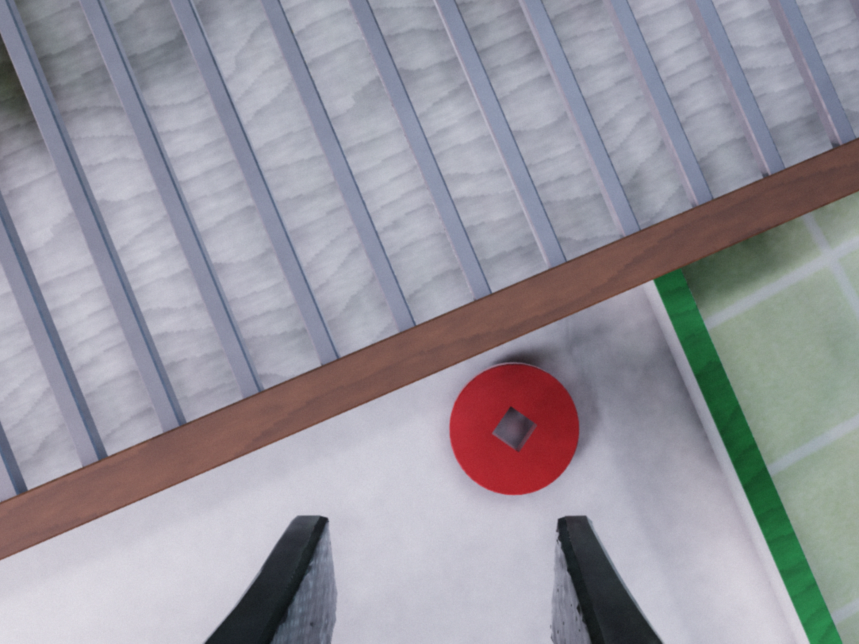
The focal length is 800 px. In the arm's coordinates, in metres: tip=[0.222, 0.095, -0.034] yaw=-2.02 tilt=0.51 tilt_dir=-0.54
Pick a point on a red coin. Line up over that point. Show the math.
Red coin: pixel (496, 456)
Spot straight below the gripper: (444, 496)
Error right in the image ≈ 0.012 m
Error up in the image ≈ 0.010 m
Image right, in the arm's axes = (cos(yaw), sin(yaw)) = (cos(-2.02), sin(-2.02)) = (-0.434, -0.901)
Image up, in the arm's axes = (-sin(yaw), cos(yaw)) = (0.901, -0.434)
Move = error right × image right + error up × image up = 0.012 × (-0.434, -0.901) + 0.010 × (0.901, -0.434) = (0.004, -0.015) m
Target = tip + move = (0.222, 0.095) + (0.004, -0.015) = (0.226, 0.080) m
Length of the move = √(0.004² + (-0.015)²) = 0.016 m
Lined up already (within 0.02 m)? 0.016 < 0.02, so yes
